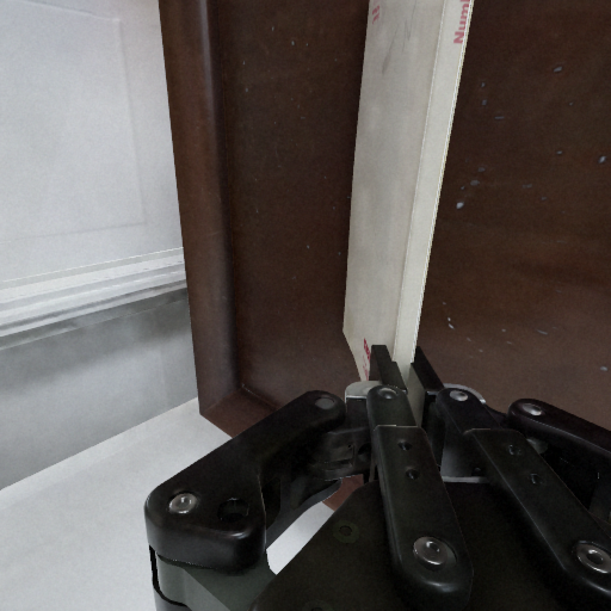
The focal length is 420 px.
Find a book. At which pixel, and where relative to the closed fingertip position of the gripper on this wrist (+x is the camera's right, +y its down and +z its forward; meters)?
(411, 179), offset (-0.002, -0.064, -0.037)

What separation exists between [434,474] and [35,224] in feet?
4.62

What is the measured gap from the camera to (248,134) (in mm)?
303

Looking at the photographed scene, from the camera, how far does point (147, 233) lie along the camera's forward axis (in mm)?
1462

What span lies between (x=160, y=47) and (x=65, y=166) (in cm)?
48.9

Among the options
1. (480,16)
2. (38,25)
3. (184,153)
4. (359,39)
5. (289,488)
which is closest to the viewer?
(289,488)

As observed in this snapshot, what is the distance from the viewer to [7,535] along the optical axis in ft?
1.40

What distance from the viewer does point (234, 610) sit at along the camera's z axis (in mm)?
70

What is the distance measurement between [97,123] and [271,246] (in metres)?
1.22

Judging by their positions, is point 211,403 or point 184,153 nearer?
point 184,153

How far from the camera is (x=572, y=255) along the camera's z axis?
184 mm

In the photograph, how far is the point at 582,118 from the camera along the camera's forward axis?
0.17 m

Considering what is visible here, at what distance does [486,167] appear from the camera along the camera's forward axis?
19.9 centimetres

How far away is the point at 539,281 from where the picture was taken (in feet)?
0.64

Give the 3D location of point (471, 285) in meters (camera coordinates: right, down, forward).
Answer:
(0.086, -0.010, 0.219)

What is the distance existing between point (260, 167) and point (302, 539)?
34.9 cm

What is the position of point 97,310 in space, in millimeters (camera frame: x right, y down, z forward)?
(-624, 16, 1272)

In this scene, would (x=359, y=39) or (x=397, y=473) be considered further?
(x=359, y=39)
